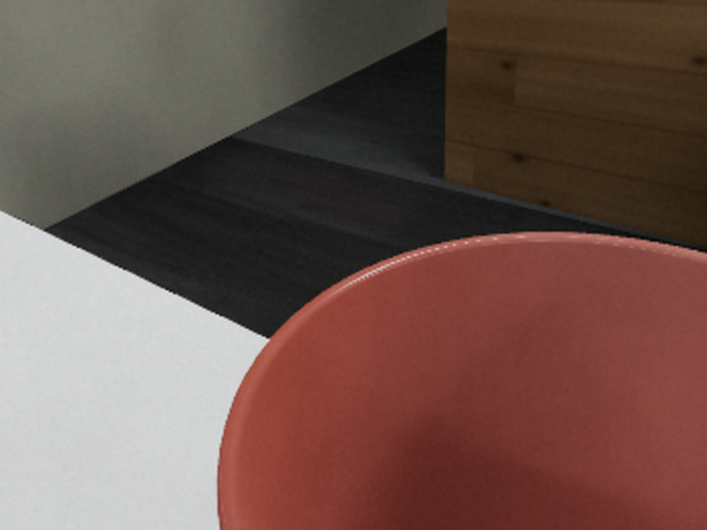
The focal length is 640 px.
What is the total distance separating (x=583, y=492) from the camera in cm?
12.7

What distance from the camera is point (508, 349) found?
0.12 m

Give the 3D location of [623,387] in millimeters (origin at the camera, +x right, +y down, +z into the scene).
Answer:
(45, 22, 112)

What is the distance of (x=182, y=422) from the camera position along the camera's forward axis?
0.673 feet

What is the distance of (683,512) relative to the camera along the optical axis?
114mm

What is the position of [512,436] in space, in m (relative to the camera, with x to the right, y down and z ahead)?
(0.030, 0.034, 0.125)

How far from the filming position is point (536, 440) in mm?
125

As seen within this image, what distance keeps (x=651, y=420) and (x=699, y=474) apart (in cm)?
1.1

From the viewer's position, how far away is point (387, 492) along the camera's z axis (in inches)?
4.80

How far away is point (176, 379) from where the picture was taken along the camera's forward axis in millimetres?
223

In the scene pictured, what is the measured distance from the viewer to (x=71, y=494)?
0.598 feet

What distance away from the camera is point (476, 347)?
11.4 centimetres

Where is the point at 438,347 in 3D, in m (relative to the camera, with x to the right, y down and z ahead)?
(0.014, 0.015, 0.112)
